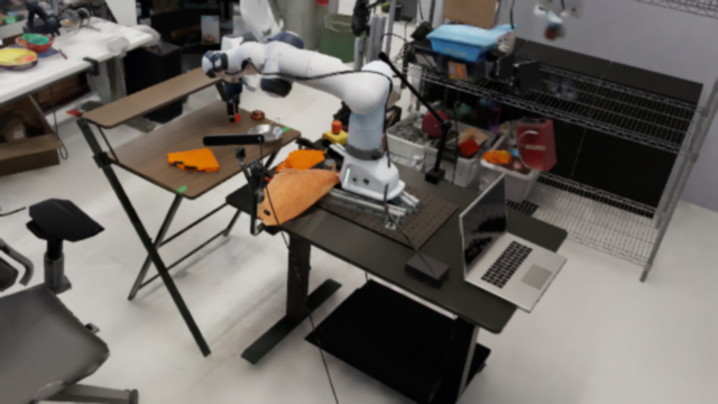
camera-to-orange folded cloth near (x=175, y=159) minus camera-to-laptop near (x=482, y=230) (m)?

0.4

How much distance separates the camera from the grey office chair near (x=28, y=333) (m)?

2.1

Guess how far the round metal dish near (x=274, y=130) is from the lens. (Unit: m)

2.8

